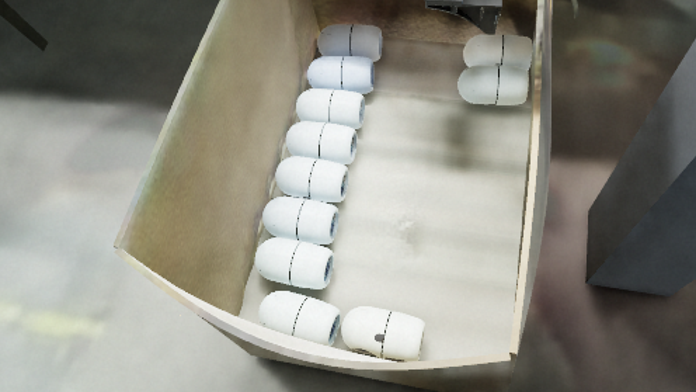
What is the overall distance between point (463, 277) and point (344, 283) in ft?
0.621

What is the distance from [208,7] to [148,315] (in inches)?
28.83

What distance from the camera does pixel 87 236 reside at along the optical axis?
1152mm

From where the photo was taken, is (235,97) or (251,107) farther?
(251,107)

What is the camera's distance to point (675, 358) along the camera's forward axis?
91.0 centimetres

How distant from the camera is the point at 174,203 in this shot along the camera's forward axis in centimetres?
65.0

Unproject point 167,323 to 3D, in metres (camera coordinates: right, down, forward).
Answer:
(-0.324, 0.230, 1.055)

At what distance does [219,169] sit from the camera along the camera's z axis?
2.520 feet

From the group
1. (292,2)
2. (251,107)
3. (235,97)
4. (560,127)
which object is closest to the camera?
(235,97)

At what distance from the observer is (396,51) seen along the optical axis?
109.0cm

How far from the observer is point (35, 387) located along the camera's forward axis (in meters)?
1.040

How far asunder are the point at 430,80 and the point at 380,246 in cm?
33.6

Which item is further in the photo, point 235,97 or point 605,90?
point 605,90

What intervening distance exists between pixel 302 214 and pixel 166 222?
287mm

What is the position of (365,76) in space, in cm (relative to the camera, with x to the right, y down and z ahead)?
(3.2, -21.1, 100.1)

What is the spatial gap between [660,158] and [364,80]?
510 millimetres

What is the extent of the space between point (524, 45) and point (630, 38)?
1.211ft

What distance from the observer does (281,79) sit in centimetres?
95.2

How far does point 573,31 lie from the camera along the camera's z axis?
1.206m

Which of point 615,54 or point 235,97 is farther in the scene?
point 615,54

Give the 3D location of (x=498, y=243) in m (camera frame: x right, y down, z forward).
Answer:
(0.243, 0.077, 0.905)

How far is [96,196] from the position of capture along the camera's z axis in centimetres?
118.9

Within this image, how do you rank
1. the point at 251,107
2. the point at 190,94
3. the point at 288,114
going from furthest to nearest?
the point at 288,114, the point at 251,107, the point at 190,94
